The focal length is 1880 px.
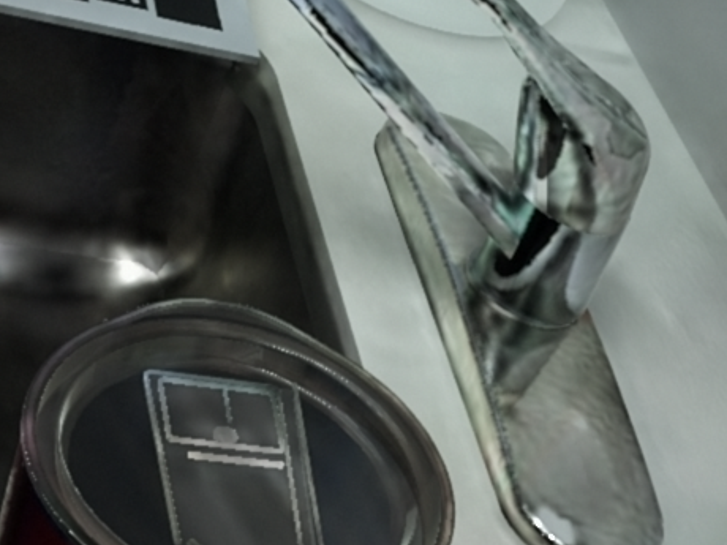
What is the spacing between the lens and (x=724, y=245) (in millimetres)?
824

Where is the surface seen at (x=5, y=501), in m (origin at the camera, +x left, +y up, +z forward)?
(0.072, -0.046, 0.374)

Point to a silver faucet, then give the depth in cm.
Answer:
[516, 267], 68.0 cm

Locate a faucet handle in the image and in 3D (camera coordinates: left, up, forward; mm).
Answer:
(582, 144), at (-73, 43, 639)

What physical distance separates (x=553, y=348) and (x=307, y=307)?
0.101 m

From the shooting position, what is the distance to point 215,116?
0.846m

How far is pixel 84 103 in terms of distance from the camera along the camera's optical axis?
84.6 centimetres

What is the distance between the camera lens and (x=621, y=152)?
0.646 m

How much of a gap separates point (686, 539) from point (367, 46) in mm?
201

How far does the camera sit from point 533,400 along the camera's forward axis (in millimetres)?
656

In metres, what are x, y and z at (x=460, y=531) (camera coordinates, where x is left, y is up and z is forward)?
(-0.032, -0.084, 0.611)

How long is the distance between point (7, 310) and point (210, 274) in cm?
9.5

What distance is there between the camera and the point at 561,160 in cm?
64.5

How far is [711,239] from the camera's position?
0.825 metres

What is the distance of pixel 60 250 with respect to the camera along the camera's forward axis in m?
0.885
